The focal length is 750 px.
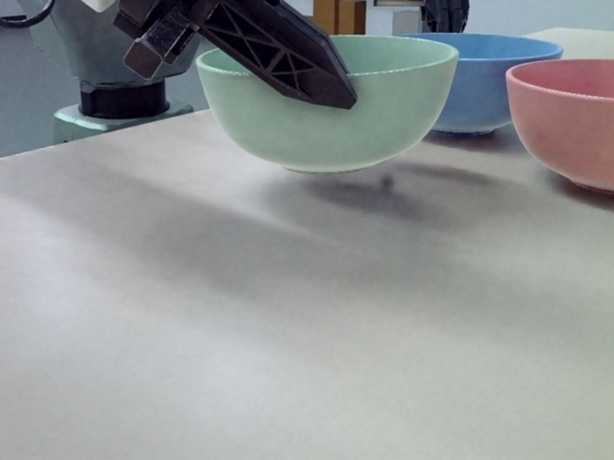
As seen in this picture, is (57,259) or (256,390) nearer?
(256,390)

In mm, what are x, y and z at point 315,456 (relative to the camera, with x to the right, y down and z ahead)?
(2, 61, 201)

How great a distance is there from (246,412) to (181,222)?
0.528 feet

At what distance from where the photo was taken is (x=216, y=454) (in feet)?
0.66

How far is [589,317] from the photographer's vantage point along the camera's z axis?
0.906 feet

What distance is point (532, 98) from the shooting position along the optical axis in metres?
0.39

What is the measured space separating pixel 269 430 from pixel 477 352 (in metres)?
0.08

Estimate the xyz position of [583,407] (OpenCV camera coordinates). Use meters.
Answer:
(0.081, 0.052, 0.224)

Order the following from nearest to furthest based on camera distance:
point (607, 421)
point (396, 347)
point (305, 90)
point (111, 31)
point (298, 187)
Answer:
point (607, 421) → point (396, 347) → point (305, 90) → point (298, 187) → point (111, 31)

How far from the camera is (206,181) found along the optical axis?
1.392ft

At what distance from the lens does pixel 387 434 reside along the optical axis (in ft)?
0.69

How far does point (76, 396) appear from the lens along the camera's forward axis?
0.23 meters

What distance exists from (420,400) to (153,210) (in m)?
0.20

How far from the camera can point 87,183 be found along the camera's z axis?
1.377ft

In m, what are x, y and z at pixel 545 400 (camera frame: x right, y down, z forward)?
(0.071, 0.051, 0.227)

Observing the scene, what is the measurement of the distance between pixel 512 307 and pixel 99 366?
0.15 metres

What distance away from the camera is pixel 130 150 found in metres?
0.48

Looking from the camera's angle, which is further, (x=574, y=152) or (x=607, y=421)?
(x=574, y=152)

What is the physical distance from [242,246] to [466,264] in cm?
9.8

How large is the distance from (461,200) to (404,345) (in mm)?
157

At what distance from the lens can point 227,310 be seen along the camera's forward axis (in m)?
0.28

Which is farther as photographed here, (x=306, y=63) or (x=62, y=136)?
(x=62, y=136)

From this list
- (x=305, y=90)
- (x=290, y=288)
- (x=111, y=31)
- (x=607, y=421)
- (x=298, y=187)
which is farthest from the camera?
(x=111, y=31)
